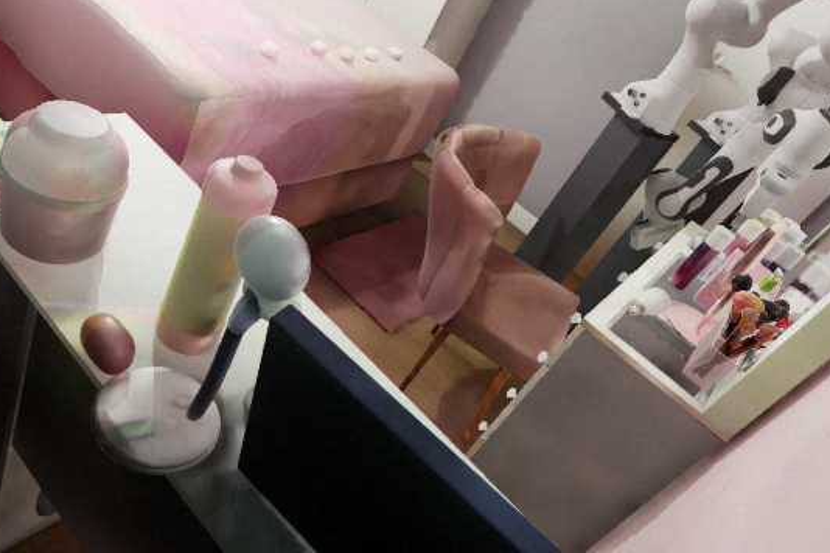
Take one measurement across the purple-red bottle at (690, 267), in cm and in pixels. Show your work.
Real span: about 13.2 cm
Edges: (673, 285), (711, 247)
Span in the image = sqrt((711 - 673)^2 + (285 - 247)^2) = 54 px
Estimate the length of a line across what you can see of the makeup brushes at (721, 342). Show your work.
Real span: about 21.9 cm
Edges: (688, 378), (764, 298)
Span in the image = sqrt((764 - 688)^2 + (378 - 298)^2) = 110 px
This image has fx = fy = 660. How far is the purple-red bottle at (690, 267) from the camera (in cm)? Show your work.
Distance = focal length * real span / span in the image = 660 * 13.2 / 54 = 161.3 cm
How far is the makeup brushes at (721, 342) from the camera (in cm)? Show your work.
Distance = focal length * real span / span in the image = 660 * 21.9 / 110 = 131.4 cm
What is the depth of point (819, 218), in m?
2.604
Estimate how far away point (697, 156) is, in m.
2.275
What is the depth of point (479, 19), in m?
3.188
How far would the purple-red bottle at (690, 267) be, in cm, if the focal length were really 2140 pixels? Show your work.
Distance = focal length * real span / span in the image = 2140 * 13.2 / 54 = 523.1 cm
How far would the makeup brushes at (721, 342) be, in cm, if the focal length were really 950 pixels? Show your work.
Distance = focal length * real span / span in the image = 950 * 21.9 / 110 = 189.1 cm
